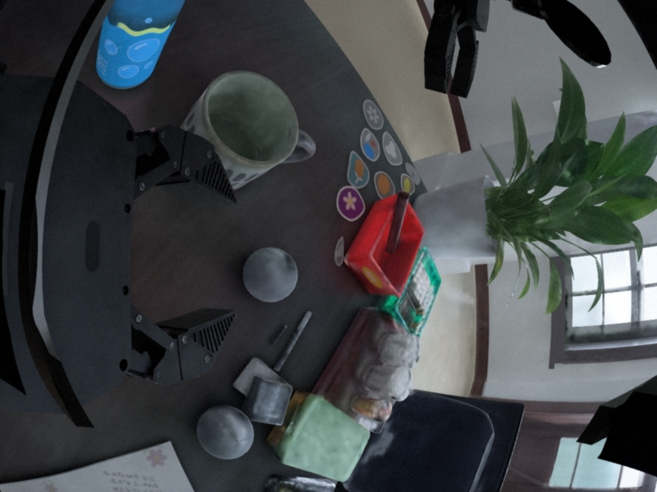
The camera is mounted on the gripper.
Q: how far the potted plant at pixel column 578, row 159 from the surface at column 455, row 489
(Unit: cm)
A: 77.1 cm
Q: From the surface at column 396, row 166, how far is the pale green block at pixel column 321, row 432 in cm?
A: 48.6 cm
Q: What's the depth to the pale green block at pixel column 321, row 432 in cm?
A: 29.2 cm
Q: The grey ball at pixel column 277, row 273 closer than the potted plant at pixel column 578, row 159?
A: yes
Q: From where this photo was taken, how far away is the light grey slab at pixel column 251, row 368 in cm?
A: 27.8 cm
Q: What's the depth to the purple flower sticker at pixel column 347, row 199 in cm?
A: 43.1 cm
